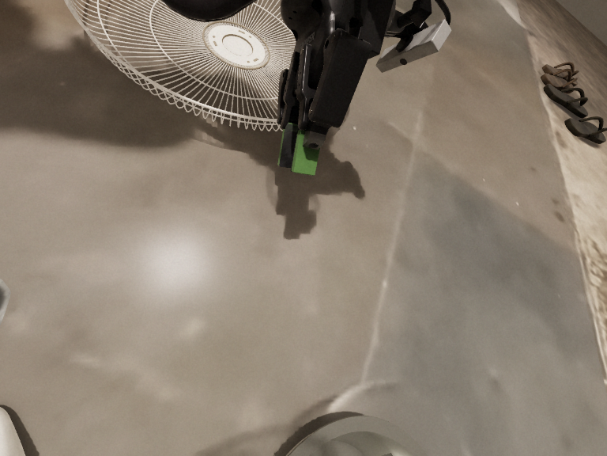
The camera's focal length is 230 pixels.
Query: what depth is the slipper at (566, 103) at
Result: 102.5 cm
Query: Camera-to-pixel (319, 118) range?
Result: 17.9 cm
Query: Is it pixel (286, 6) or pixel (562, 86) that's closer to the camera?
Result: Pixel (286, 6)
